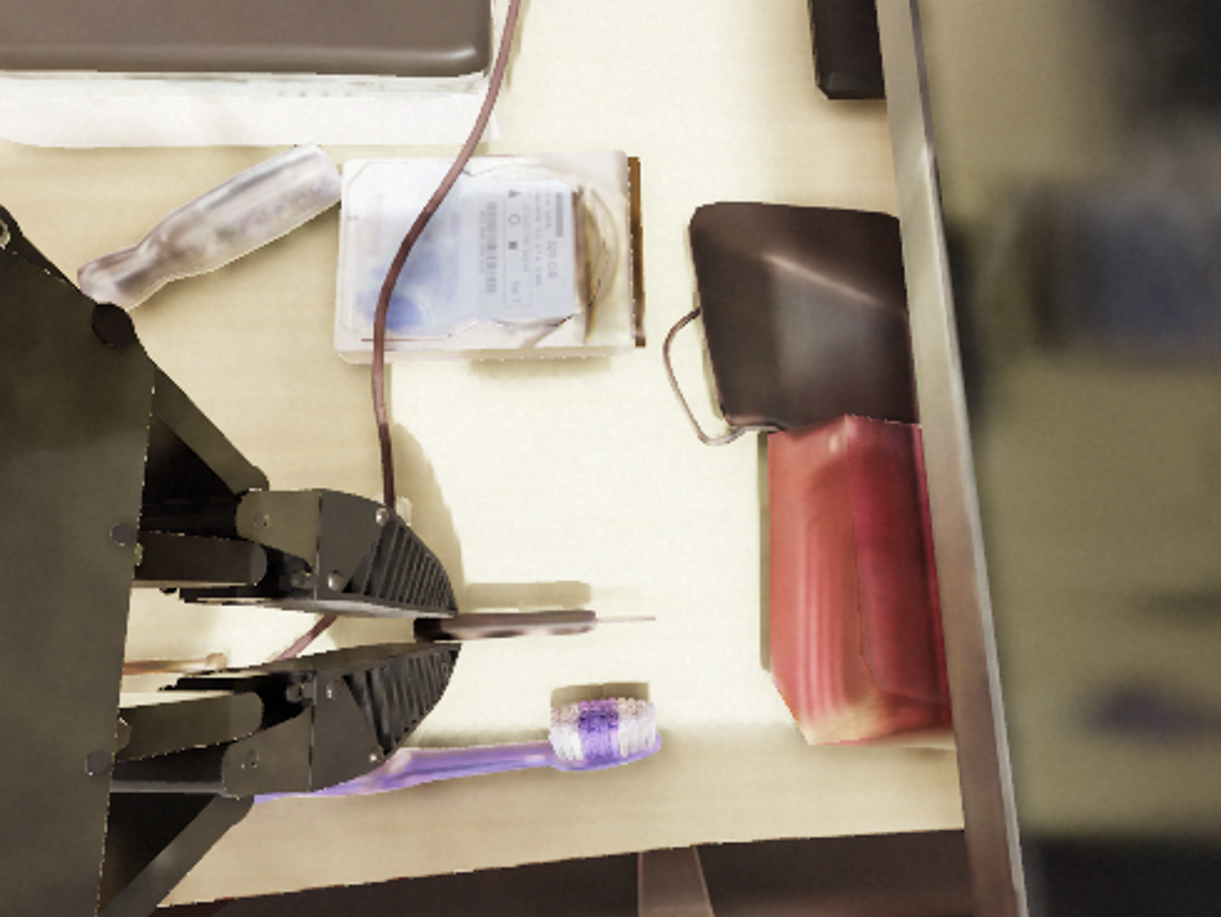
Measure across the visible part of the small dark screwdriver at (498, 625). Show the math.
Physical span ≈ 6.8 cm
Opposite edges: (411, 629), (654, 618)
Apparent span = √((654 − 411)² + (629 − 618)²) = 243 px
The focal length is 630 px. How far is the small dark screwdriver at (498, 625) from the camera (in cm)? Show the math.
Distance from the camera = focal length × physical span / apparent span = 630 × 6.8 / 243 = 17.6 cm
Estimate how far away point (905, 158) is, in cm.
17.0
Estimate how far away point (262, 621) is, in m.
0.20
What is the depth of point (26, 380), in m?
0.06
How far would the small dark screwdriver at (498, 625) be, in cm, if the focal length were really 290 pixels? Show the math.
Distance from the camera = focal length × physical span / apparent span = 290 × 6.8 / 243 = 8.1 cm
